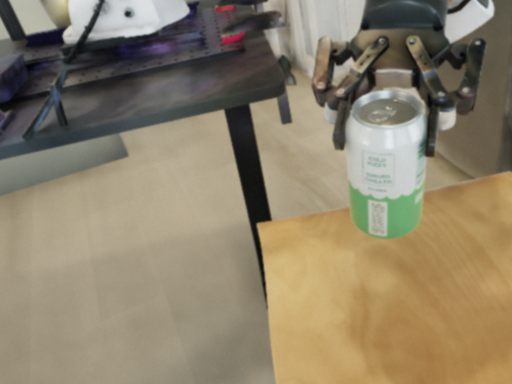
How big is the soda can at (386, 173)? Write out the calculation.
True size: about 12.8 cm
Edges: (386, 89), (386, 239)
Apparent size = 239 - 89 = 150 px
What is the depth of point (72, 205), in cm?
182.2
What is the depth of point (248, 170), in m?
1.04
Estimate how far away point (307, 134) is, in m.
2.03
